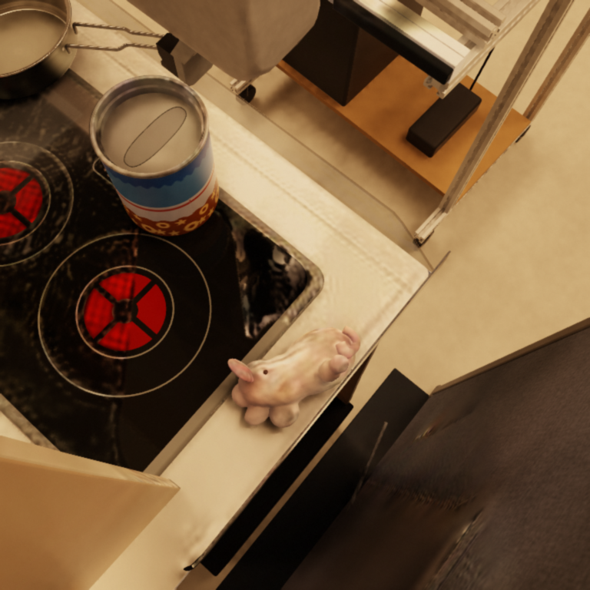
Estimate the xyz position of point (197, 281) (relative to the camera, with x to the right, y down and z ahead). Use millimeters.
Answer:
(-62, -9, 409)

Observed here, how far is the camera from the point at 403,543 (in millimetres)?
596

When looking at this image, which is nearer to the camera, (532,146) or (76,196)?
(76,196)

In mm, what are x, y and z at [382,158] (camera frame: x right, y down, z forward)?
(168, -260, 1222)

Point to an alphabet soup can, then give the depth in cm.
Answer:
(166, 120), 36.6 cm

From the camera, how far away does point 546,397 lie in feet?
1.79

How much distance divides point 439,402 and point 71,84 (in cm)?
70.6

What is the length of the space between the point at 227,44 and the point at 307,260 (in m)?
0.23

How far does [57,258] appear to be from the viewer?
41.1 cm

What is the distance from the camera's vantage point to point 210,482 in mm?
374

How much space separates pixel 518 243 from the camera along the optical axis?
117.4 centimetres

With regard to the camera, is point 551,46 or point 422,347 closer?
point 422,347

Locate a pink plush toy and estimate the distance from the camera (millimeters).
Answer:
[306, 361], 367 millimeters

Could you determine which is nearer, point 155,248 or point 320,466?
point 155,248

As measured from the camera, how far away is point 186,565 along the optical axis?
35.9 cm

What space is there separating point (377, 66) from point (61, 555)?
1064 millimetres

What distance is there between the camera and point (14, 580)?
0.670 feet

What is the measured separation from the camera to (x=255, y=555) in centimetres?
98.6

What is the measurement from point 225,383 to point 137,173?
13.4 centimetres
